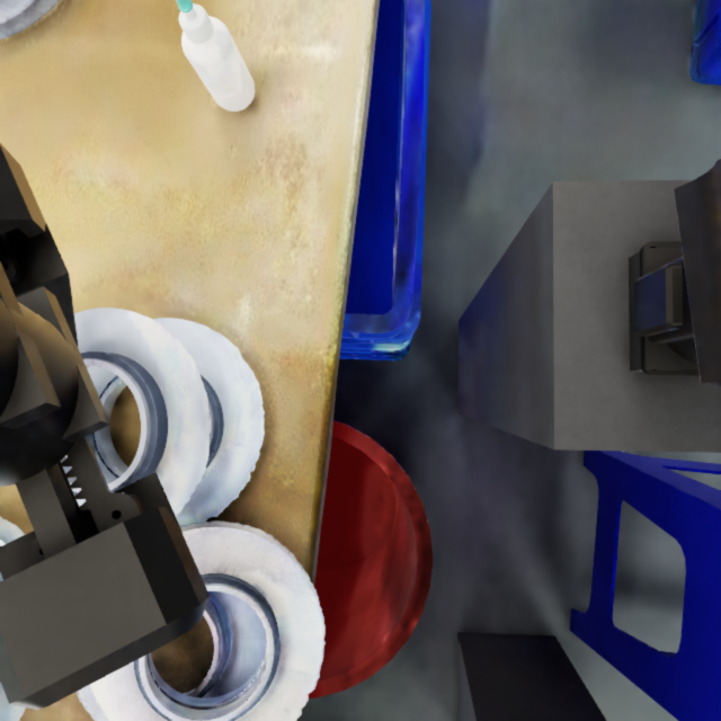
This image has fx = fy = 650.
Depth comparison between the white ring @ (179,697) and the blue crate @ (374,346): which is farther? -> blue crate
Give me the range from the camera to the white glue bottle @ (220,78). Use mm. Leave out the unit. -> 312
Is it the surface at (232,193) or the surface at (370,491) that's closer to the camera? -> surface at (232,193)
How far off is the surface at (370,491) from the white glue bottle @ (220,78) (mm)? Leave out the unit. -> 742
Is the surface at (297,610) less than 790 mm out from the lens? -> Yes
